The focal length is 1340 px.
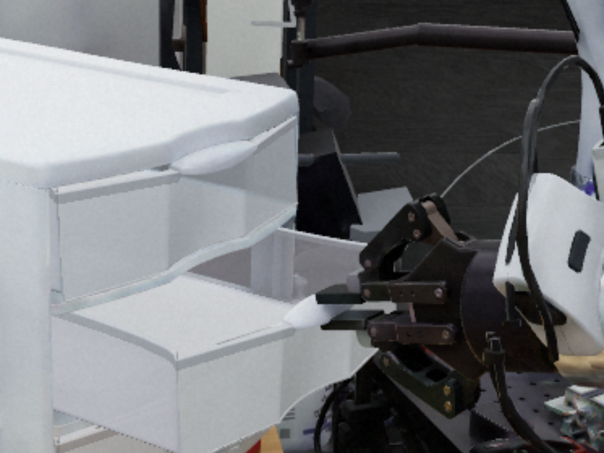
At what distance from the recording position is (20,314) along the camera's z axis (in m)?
0.792

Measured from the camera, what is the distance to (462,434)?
1129 millimetres

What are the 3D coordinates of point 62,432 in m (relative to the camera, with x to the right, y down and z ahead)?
(-0.144, 0.124, 0.810)

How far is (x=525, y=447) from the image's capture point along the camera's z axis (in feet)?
3.375

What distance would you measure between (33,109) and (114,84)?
0.097m

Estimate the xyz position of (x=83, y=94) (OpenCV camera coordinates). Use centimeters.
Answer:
(-15.4, -9.3, 95.3)

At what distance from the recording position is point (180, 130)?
0.846m

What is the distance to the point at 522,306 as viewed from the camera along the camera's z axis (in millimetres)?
665

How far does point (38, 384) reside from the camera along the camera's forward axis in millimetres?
798

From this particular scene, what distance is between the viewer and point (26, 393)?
2.643ft

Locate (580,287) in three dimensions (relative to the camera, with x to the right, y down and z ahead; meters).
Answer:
(0.138, 0.030, 0.660)

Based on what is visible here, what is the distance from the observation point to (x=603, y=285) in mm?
664

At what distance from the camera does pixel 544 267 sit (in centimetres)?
65.0
